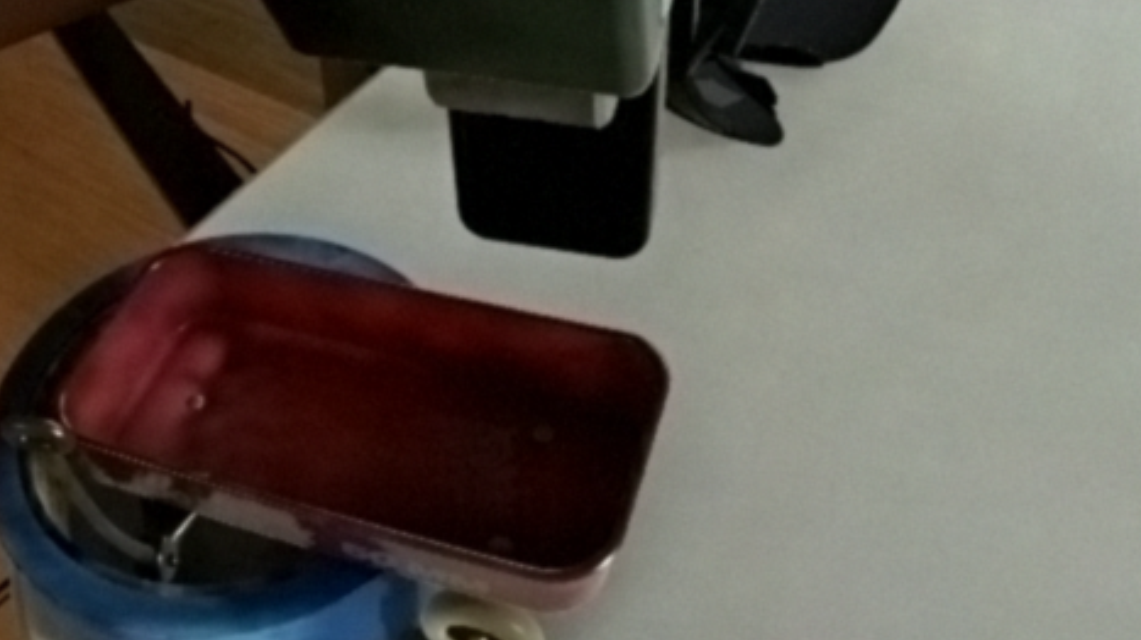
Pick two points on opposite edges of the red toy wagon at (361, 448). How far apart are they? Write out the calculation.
Real size ≈ 10.1 cm
Edge pixels: (68, 370), (629, 520)
Size in the image = √((629 - 68)² + (520 - 370)²) = 581 px
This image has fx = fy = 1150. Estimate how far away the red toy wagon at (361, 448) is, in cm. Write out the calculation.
Distance = focal length × real size / size in the image = 1150 × 10.1 / 581 = 20.0 cm
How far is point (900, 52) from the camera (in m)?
0.32
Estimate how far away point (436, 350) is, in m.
0.21
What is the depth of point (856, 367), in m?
0.24
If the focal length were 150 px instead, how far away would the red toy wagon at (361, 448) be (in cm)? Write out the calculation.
Distance = focal length × real size / size in the image = 150 × 10.1 / 581 = 2.6 cm
